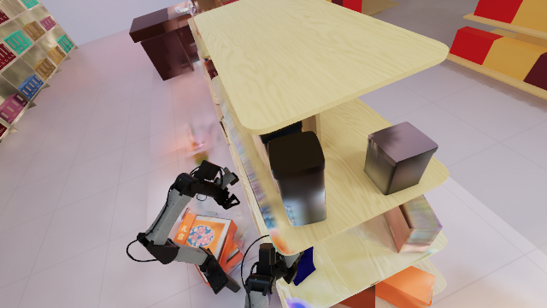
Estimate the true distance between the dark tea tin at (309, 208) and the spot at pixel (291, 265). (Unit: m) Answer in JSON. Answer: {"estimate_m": 0.320}
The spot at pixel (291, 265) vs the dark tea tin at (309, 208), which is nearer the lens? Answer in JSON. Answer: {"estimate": "dark tea tin at (309, 208)"}
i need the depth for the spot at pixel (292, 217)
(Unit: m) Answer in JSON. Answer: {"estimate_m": 0.629}
